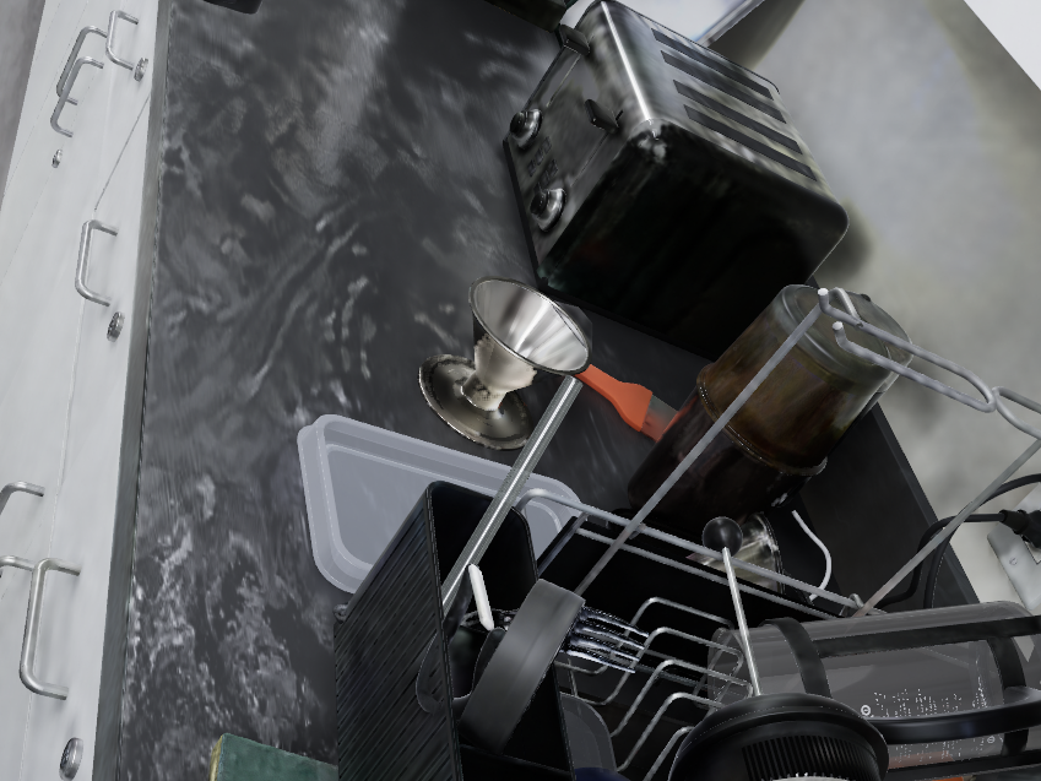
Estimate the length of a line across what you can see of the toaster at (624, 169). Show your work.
Physical span ≈ 32.8 cm
Endpoints: (516, 113), (816, 268)
Span in pixels = √((816 − 516)² + (268 − 113)²) = 338 px
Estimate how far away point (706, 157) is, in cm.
124.5
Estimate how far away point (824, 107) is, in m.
1.477
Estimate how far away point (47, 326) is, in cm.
144.9
